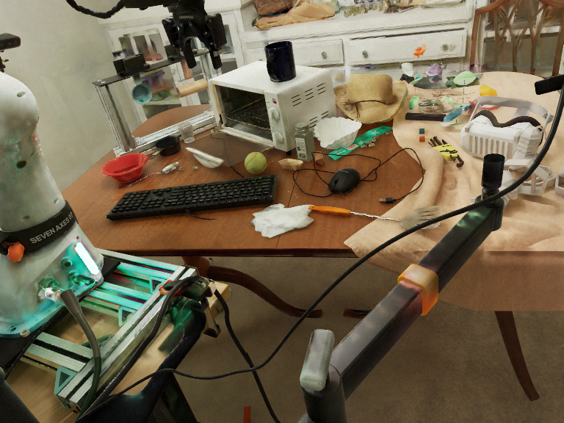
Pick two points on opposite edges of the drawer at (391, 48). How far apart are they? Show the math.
Real size ≈ 65.5 cm
Opposite edges: (346, 52), (465, 43)
Apparent size = √((465 - 346)² + (52 - 43)²) = 119 px
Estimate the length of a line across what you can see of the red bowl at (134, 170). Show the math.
Real size ≈ 12.6 cm
Opposite edges: (105, 175), (146, 161)
Apparent size = √((146 - 105)² + (175 - 161)²) = 43 px
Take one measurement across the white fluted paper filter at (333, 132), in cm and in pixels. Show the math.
Real size ≈ 12.9 cm
Opposite edges: (314, 132), (357, 132)
Apparent size = 357 - 314 = 43 px
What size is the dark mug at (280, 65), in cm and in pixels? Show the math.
Real size ≈ 12.7 cm
Opposite edges: (277, 41), (283, 82)
Apparent size = √((283 - 277)² + (82 - 41)²) = 41 px
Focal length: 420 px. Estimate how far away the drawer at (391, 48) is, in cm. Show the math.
Distance from the camera = focal length · real size / apparent size = 420 · 65.5 / 119 = 231.2 cm
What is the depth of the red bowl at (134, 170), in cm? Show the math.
Distance from the camera = focal length · real size / apparent size = 420 · 12.6 / 43 = 123.1 cm
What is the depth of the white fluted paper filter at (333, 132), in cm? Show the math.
Distance from the camera = focal length · real size / apparent size = 420 · 12.9 / 43 = 126.0 cm
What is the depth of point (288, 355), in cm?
159.8
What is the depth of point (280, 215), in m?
0.992
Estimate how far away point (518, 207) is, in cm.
87.6
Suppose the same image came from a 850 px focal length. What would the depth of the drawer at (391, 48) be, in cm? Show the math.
Distance from the camera = focal length · real size / apparent size = 850 · 65.5 / 119 = 467.9 cm
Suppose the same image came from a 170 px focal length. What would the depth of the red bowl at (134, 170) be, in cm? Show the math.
Distance from the camera = focal length · real size / apparent size = 170 · 12.6 / 43 = 49.8 cm
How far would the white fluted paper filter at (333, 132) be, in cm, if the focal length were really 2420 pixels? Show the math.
Distance from the camera = focal length · real size / apparent size = 2420 · 12.9 / 43 = 726.0 cm
